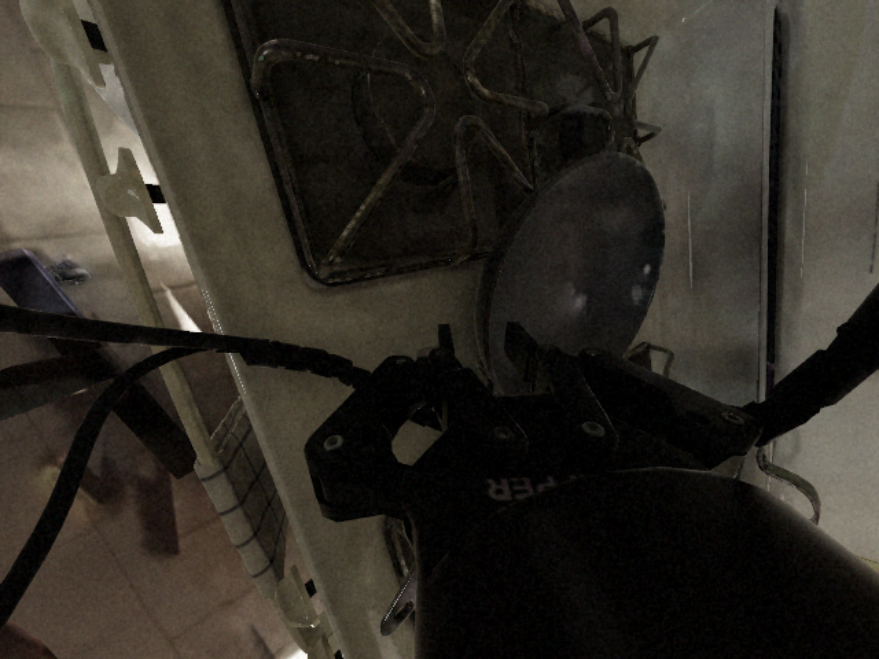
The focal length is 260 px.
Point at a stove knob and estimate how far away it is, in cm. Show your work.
Location: (301, 611)
Edge pixels: (274, 598), (313, 595)
Size in the image = √((313 - 274)² + (598 - 595)²) = 39 px
True size ≈ 3.3 cm
Distance = focal length · true size / size in the image = 260 · 3.3 / 39 = 22.0 cm
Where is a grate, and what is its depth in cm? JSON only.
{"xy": [585, 48], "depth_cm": 24.2}
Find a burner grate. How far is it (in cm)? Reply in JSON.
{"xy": [313, 51], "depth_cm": 13.0}
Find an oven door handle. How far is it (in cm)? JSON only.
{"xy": [99, 166], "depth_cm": 20.3}
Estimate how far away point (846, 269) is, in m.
0.272
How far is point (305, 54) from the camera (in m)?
0.129
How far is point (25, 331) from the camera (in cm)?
6.0
